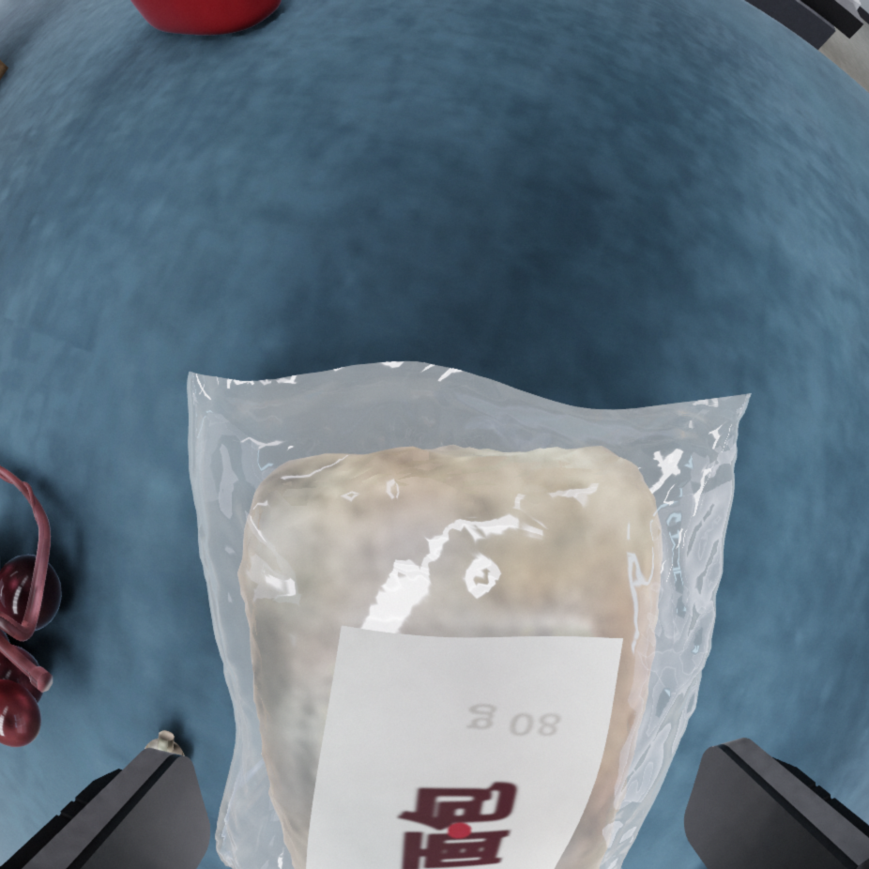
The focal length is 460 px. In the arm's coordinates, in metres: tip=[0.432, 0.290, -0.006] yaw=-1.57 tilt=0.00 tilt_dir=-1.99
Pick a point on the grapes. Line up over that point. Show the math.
Grapes: pixel (28, 602)
Spot straight below the gripper: (447, 744)
Error right in the picture ~ -0.108 m
Error up in the picture ~ 0.021 m
Picture right, in the arm's axes = (cos(yaw), sin(yaw)) = (cos(-1.57), sin(-1.57)) = (0.001, -1.000)
Picture up, in the arm's axes = (-sin(yaw), cos(yaw)) = (1.000, 0.001)
Move = error right * picture right + error up * picture up = -0.108 * (0.001, -1.000) + 0.021 * (1.000, 0.001) = (0.021, 0.108) m
New position = tip + move = (0.432, 0.290) + (0.021, 0.108) = (0.453, 0.398) m
Distance to move = sqrt(0.021**2 + 0.108**2) = 0.110 m
Lined up to begin with (within 0.02 m)? 0.110 >= 0.02, so no
